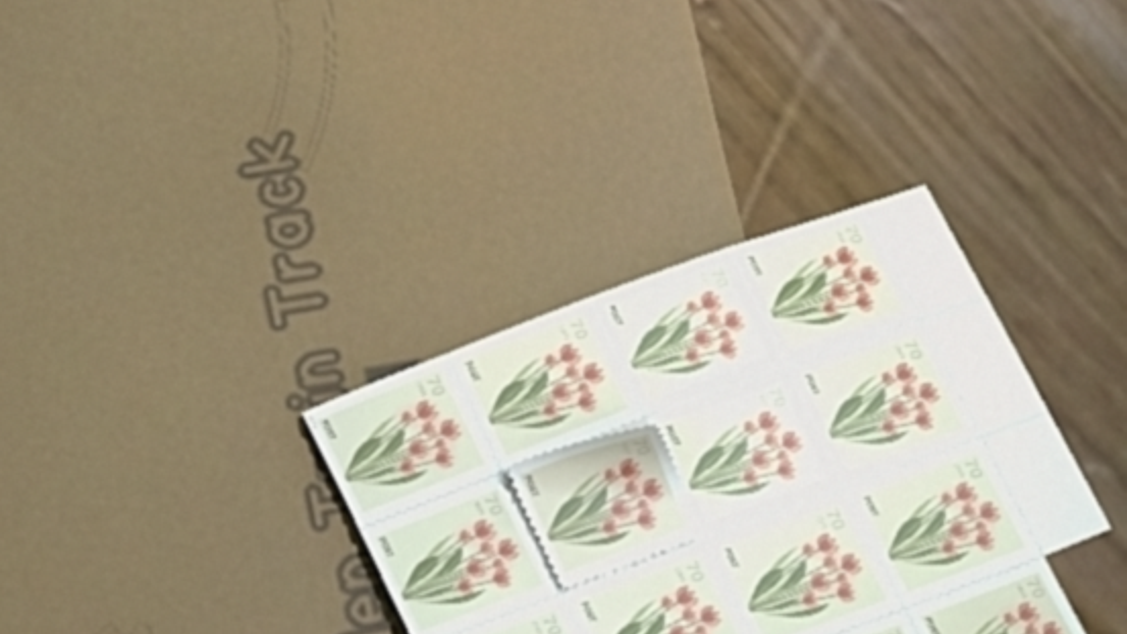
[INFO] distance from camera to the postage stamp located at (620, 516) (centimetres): 89
